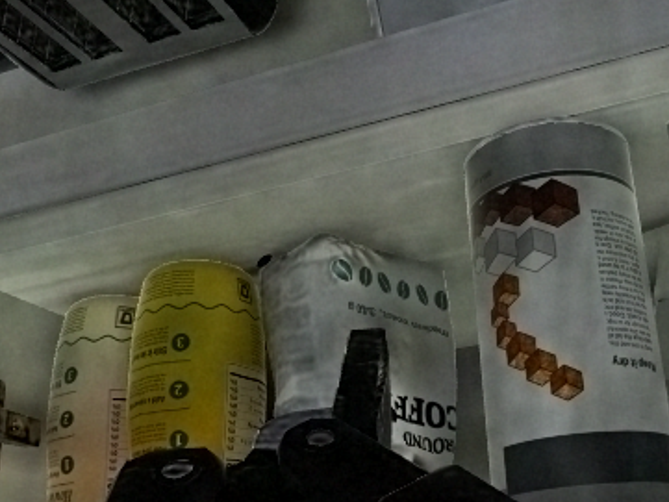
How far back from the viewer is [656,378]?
0.316 meters

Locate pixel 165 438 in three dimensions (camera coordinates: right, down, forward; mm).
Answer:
(-85, 97, 436)

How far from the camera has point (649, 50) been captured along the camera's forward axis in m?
0.347

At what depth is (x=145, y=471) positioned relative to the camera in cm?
11.2

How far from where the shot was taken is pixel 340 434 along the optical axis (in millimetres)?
115

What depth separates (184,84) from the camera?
2.985 feet

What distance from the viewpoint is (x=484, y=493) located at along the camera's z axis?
9.2 cm

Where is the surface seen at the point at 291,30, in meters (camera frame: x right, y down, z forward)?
(-0.039, -0.218, 0.870)

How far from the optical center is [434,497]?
0.092 m

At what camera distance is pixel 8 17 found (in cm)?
85.6

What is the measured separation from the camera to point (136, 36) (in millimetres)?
842

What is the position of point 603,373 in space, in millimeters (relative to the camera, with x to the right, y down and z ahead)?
(103, 47, 306)
